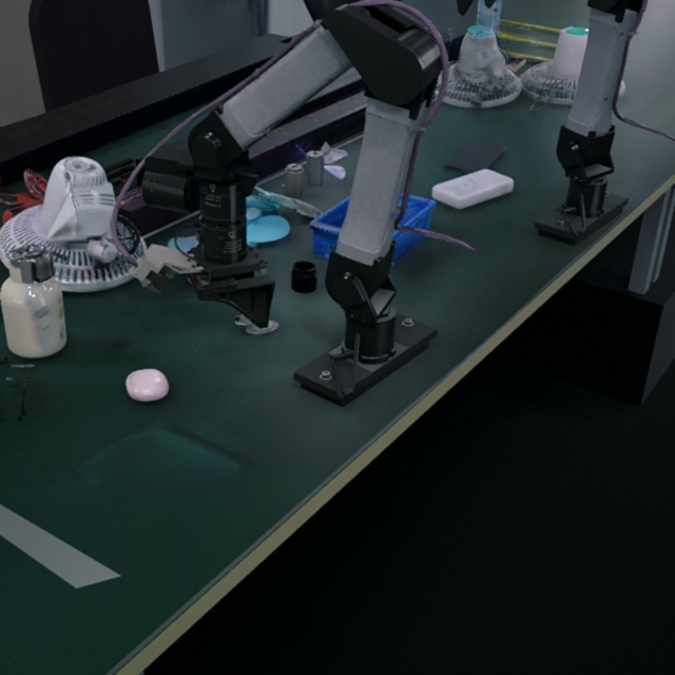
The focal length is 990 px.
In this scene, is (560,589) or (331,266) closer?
(331,266)

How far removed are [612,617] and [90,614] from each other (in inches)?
52.00

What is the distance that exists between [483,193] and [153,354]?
29.12 inches

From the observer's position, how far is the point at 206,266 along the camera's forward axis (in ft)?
4.07

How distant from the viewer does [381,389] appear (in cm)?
122.8

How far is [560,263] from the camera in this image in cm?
156.4

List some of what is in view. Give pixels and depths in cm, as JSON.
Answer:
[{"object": "black small cup", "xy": [301, 270], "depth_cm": 142.3}, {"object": "white water bottle", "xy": [31, 320], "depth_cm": 122.4}, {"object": "white desk fan", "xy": [478, 57], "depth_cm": 223.7}]

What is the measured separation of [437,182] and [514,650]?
0.88 metres

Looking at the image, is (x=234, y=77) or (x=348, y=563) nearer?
(x=348, y=563)

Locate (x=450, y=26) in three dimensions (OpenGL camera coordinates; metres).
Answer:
(0.337, 0.924, -2.949)

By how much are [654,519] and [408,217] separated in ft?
3.28

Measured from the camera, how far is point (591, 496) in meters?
2.25

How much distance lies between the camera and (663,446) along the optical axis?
2429 mm

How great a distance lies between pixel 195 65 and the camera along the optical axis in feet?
7.54

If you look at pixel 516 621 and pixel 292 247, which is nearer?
pixel 292 247

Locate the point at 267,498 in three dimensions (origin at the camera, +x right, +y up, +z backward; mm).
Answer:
(-74, -169, -1039)

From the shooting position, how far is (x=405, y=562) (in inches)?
80.37

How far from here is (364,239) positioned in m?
1.15
